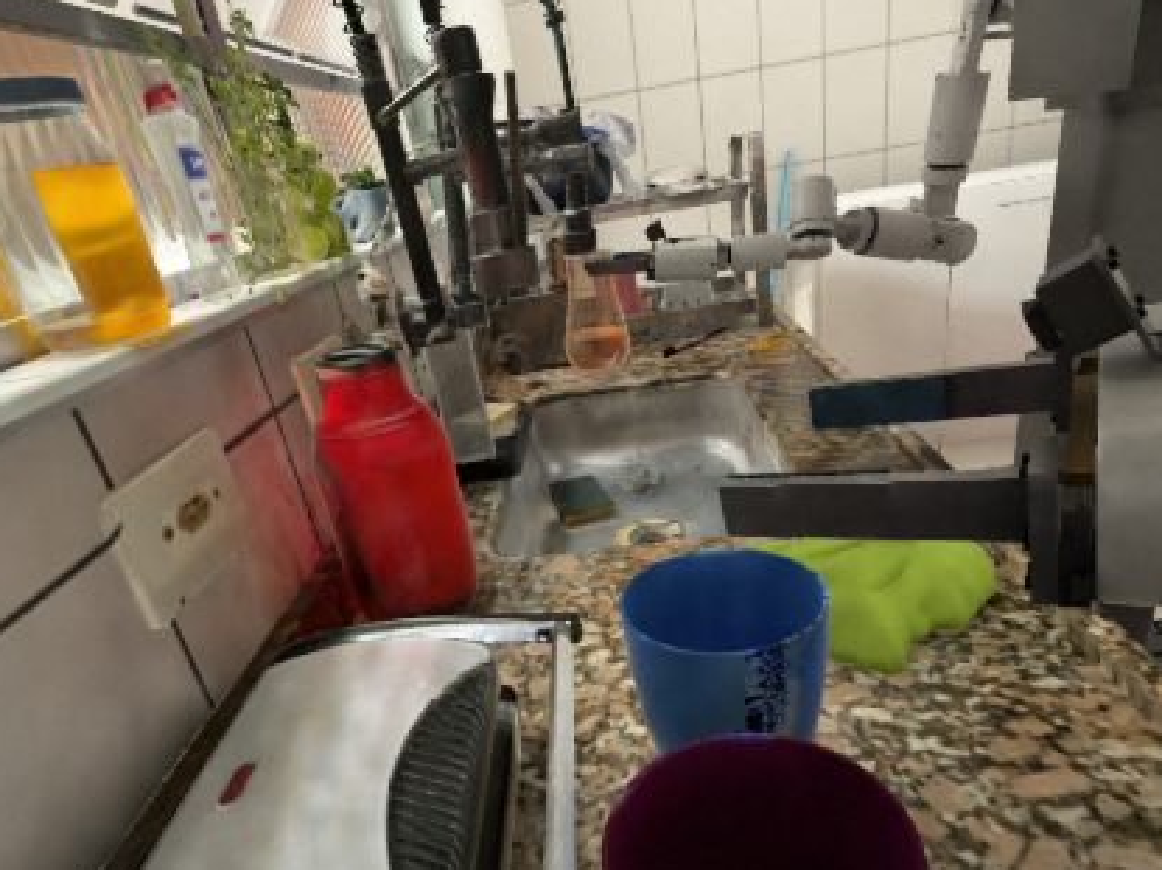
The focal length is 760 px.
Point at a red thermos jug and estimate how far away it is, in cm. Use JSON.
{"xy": [382, 426], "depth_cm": 52.8}
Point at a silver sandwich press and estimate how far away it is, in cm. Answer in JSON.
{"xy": [354, 829], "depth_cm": 31.7}
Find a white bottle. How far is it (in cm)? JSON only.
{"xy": [180, 174], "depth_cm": 53.5}
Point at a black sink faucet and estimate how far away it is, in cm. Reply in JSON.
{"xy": [505, 219], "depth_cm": 53.0}
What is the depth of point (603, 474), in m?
1.182
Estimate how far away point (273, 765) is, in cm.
36.0
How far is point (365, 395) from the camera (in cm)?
52.7
